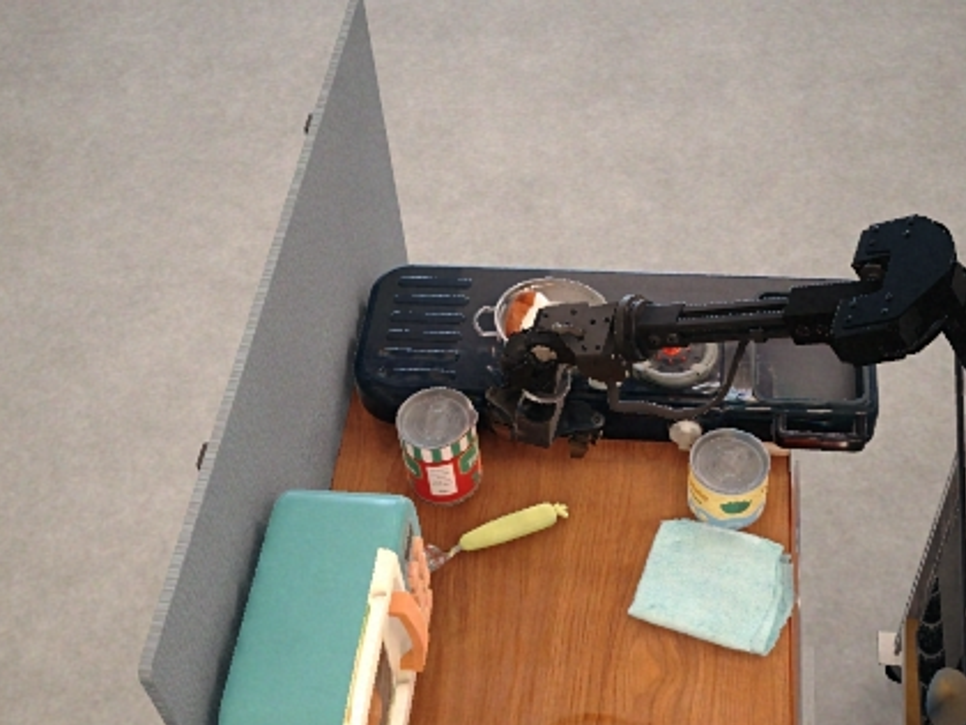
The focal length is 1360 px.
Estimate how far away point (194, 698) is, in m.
0.916
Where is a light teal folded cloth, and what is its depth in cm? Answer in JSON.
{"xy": [748, 597], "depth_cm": 110.9}
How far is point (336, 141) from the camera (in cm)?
119.7
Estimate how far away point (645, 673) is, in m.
1.083
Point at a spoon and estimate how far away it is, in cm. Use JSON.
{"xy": [541, 514], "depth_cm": 116.5}
